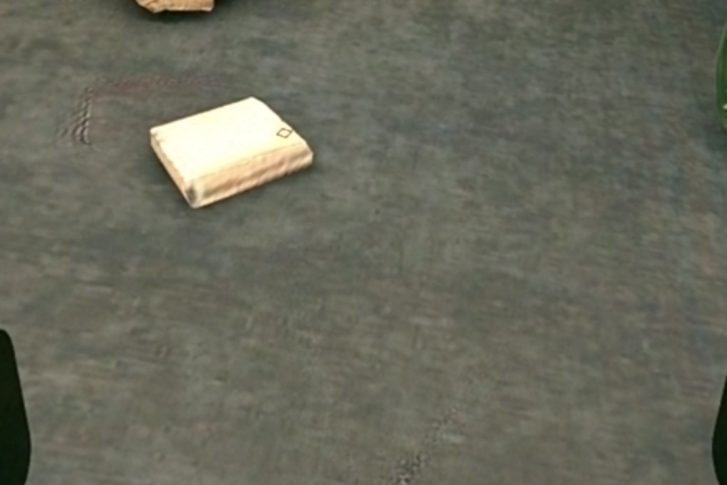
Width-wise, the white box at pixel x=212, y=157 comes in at 7.2 cm.
